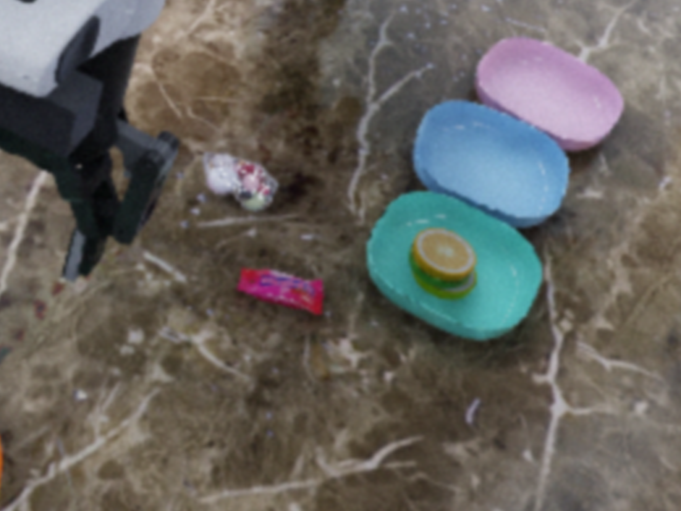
Question: distance camera the small blue dish at [535, 182]
[a] 533.3 centimetres
[b] 123.8 centimetres
[c] 257.0 centimetres
Answer: [b]

Question: Compute the depth of the small green dish at [519, 284] in camera coordinates.
[a] 113.6 centimetres
[b] 236.0 centimetres
Answer: [a]

Question: how far away is the pink wrapped candy at [257, 284] from the camera in this shot
[a] 104.1 centimetres
[b] 54.2 centimetres
Answer: [a]

Question: camera to pixel [582, 417] distance pls
[a] 105.9 centimetres
[b] 69.1 centimetres
Answer: [a]

Question: How much distance lies between the pink wrapped candy at [257, 284] and the small pink dish at [561, 87], point to point?
[a] 65.5 centimetres
[b] 45.1 centimetres
[c] 138.1 centimetres
[d] 95.1 centimetres
Answer: [b]

